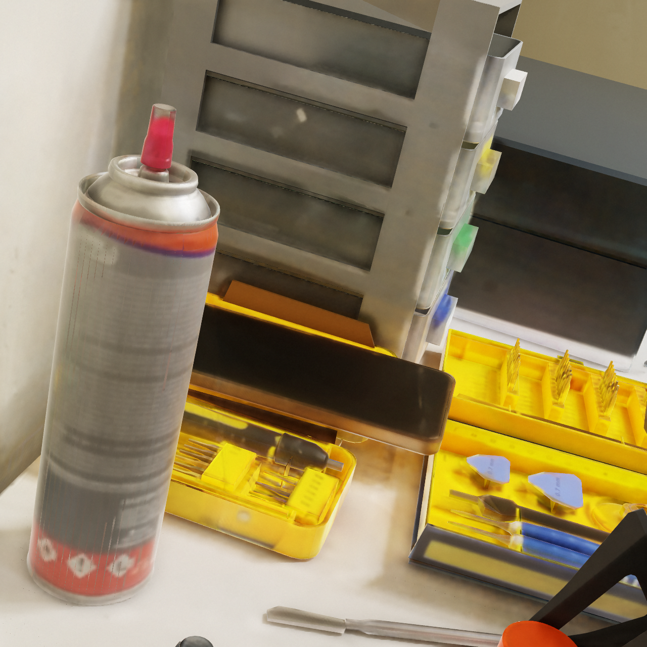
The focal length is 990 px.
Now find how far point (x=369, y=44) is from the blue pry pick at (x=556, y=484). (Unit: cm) About 27.1 cm apart.
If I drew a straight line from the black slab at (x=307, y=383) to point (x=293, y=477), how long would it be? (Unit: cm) About 5.8 cm, straight-line.
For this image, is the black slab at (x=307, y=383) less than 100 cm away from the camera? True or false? True
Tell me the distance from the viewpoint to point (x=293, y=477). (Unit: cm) 52.2 cm or so.
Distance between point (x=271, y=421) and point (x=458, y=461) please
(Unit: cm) That's roughly 11.5 cm.
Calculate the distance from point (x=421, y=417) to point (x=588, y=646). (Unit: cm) ~16.6 cm
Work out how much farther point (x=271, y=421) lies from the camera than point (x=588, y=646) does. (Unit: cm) 12.5 cm more distance.
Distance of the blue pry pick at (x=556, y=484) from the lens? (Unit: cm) Roughly 54.7 cm.
